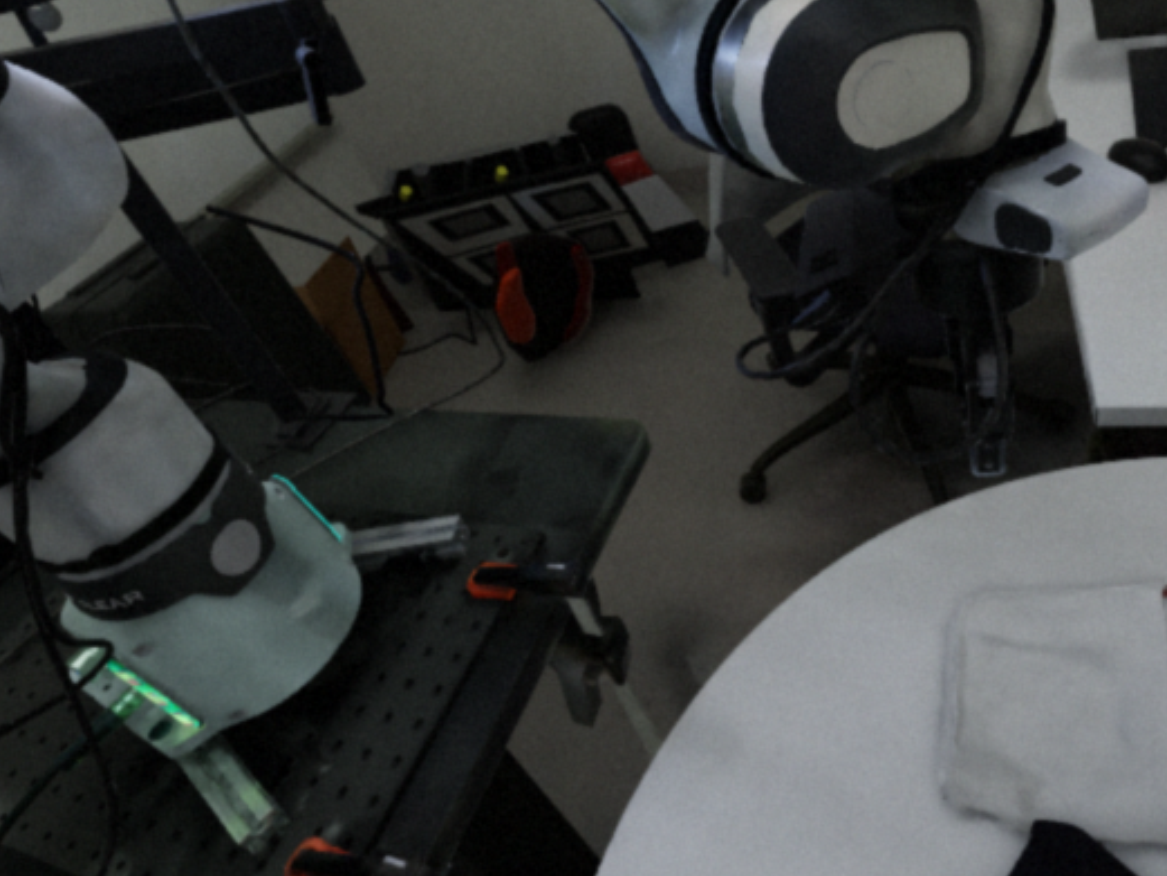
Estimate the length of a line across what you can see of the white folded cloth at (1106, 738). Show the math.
Physical size ≈ 17.8 cm
Edge pixels: (1106, 589), (1106, 840)
Size in the image = 840 - 589 = 251 px
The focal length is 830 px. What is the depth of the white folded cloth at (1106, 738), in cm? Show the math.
Distance from the camera = focal length · physical size / size in the image = 830 · 17.8 / 251 = 58.9 cm
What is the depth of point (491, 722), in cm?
55.3
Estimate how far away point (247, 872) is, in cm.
50.5
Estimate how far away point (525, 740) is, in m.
1.480
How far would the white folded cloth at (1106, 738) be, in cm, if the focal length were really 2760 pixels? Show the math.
Distance from the camera = focal length · physical size / size in the image = 2760 · 17.8 / 251 = 195.7 cm
